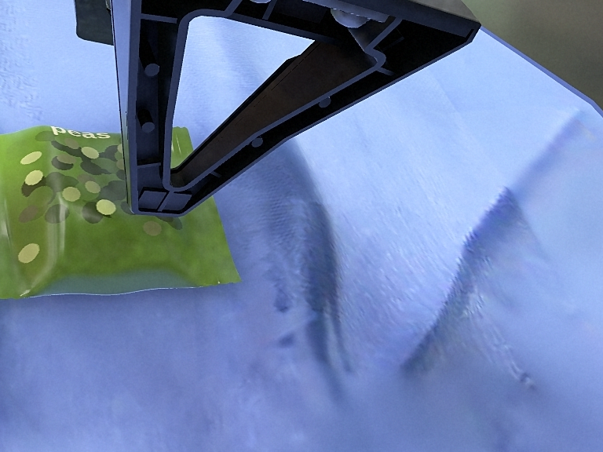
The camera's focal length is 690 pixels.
Give me the depth of the spot at (x=9, y=236). (Unit: centimeters) -> 18.0
How far into the scene is the spot at (x=71, y=151), counting from the camera? (Unit: centimeters) -> 19.7
When you look at this photo, can you tell me which of the two, the spot at (x=168, y=88) or the spot at (x=52, y=176), is positioned farther away from the camera that took it? -> spot at (x=52, y=176)
Relative to the spot at (x=257, y=11), how far back does the spot at (x=142, y=238) sit? (Unit: centimeters) -> 5.8
Quick one: depth of the green pea packet at (x=59, y=191)? (Unit: centimeters) -> 18.4
How far is the spot at (x=27, y=277) from me, looking through this camera? (Unit: centimeters) -> 17.3
